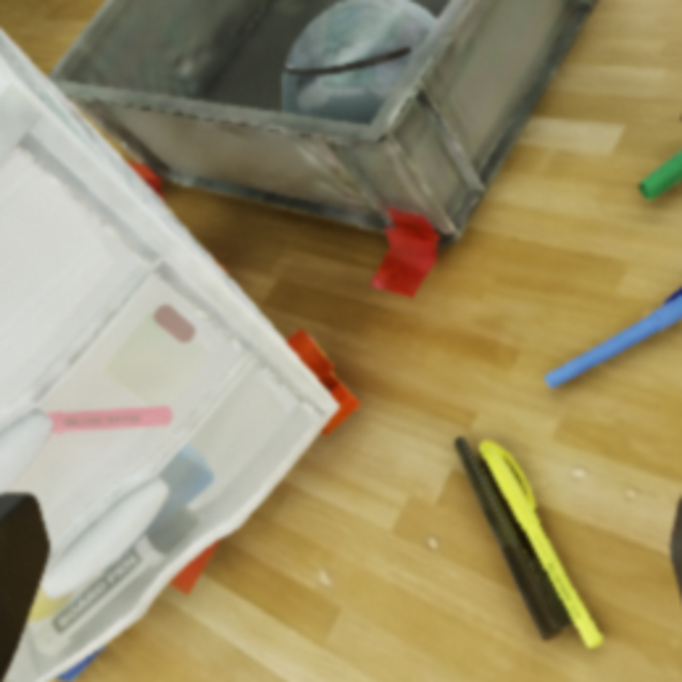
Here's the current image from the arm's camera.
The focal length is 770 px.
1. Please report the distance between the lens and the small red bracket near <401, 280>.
57.7 centimeters
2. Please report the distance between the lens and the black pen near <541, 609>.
39.1 centimeters
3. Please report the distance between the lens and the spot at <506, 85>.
58.6 centimeters
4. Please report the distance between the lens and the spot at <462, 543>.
44.6 centimeters
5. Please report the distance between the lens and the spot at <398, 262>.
58.8 centimeters
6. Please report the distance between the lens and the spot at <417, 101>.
51.4 centimeters
